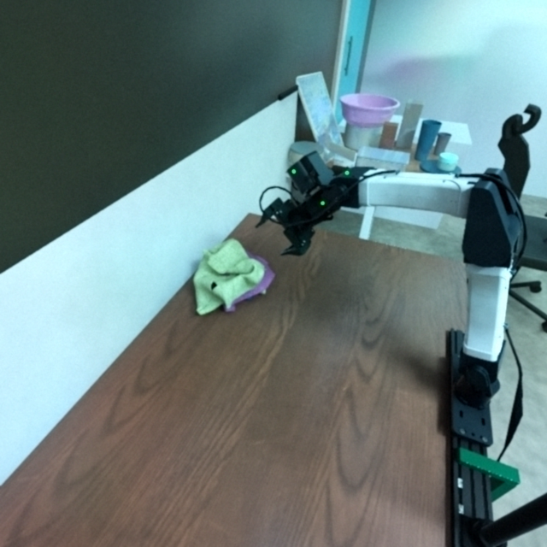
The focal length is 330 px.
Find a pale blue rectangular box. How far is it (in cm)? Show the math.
Location: (371, 153)
Endpoints: (358, 151), (409, 159)
Span in pixels = √((409 − 358)² + (159 − 151)²) = 52 px
True span ≈ 24.8 cm
Depth = focal length × true span / span in pixels = 330 × 24.8 / 52 = 157.4 cm
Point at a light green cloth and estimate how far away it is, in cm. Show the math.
Location: (239, 278)
Endpoints: (195, 294), (246, 254)
Span in pixels = √((246 − 195)² + (294 − 254)²) = 65 px
True span ≈ 17.8 cm
Depth = focal length × true span / span in pixels = 330 × 17.8 / 65 = 90.4 cm
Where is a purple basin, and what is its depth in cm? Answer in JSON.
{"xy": [370, 106], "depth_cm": 195.6}
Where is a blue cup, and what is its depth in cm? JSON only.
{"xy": [426, 144], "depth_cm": 172.3}
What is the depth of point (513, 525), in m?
0.441
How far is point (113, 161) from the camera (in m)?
0.628
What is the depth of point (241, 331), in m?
0.851
